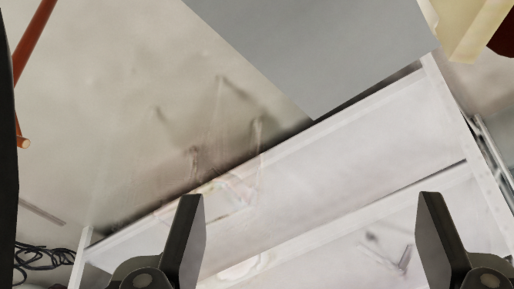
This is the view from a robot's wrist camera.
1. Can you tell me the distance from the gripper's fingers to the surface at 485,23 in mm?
122
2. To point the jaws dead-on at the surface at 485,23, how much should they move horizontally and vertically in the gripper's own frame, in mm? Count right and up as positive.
84, 43
